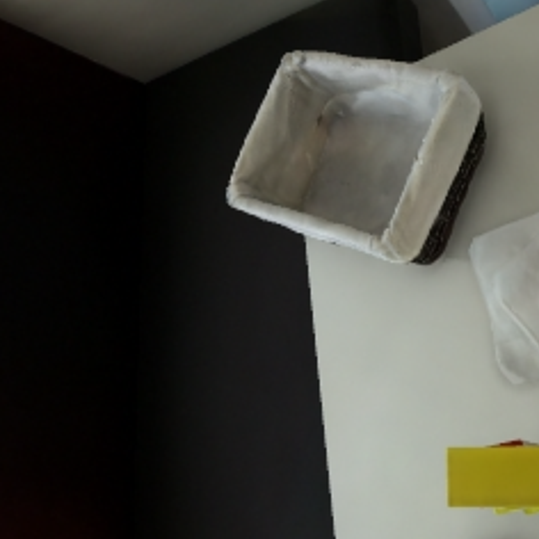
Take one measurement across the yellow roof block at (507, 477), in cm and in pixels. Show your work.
Real span ≈ 2.8 cm
Edges: (507, 448), (507, 507)
Span in the image = 507 − 448 = 59 px
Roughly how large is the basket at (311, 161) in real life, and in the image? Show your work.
Real span ≈ 18.6 cm
Edges: (260, 109), (468, 184)
Span in the image = √((468 − 260)² + (184 − 109)²) = 221 px
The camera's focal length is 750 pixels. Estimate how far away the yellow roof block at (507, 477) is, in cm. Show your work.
Distance = focal length × real span ÷ span in the image = 750 × 2.8 ÷ 59 = 35.6 cm
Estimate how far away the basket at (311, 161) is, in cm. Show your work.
Distance = focal length × real span ÷ span in the image = 750 × 18.6 ÷ 221 = 63.1 cm
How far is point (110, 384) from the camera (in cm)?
107.4
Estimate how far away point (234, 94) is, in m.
1.155
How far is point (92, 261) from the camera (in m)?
1.098
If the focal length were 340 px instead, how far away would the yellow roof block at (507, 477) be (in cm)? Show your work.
Distance = focal length × real span ÷ span in the image = 340 × 2.8 ÷ 59 = 16.1 cm
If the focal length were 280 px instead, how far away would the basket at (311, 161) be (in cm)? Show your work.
Distance = focal length × real span ÷ span in the image = 280 × 18.6 ÷ 221 = 23.6 cm
